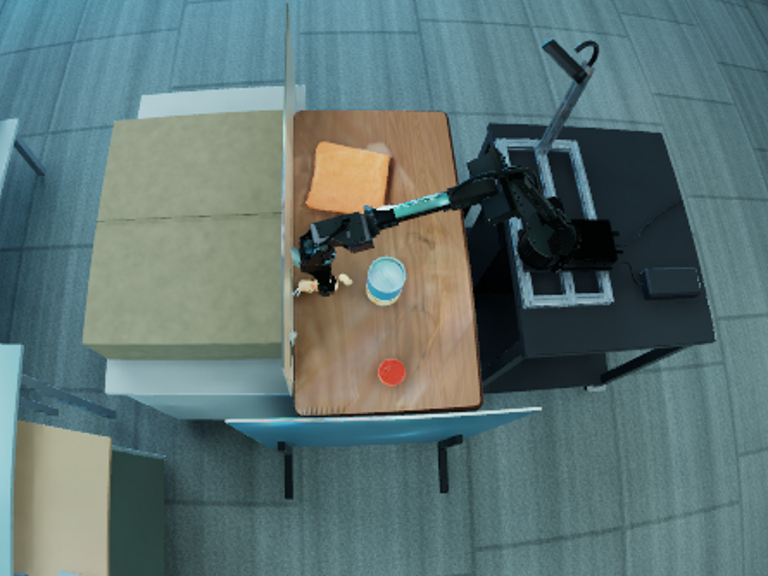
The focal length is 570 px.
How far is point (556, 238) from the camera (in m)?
0.948
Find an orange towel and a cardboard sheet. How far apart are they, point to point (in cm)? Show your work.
Orange towel: pixel (335, 178), depth ≈ 112.4 cm
Cardboard sheet: pixel (290, 342), depth ≈ 98.0 cm
Difference across the image ≈ 31.9 cm
Depth difference = 112.4 − 98.0 = 14.4 cm
Straight-line distance = √(difference across the image² + depth difference²) = √(31.9² + 14.4²) = 35.0 cm
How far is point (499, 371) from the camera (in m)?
1.228
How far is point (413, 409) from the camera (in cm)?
97.3
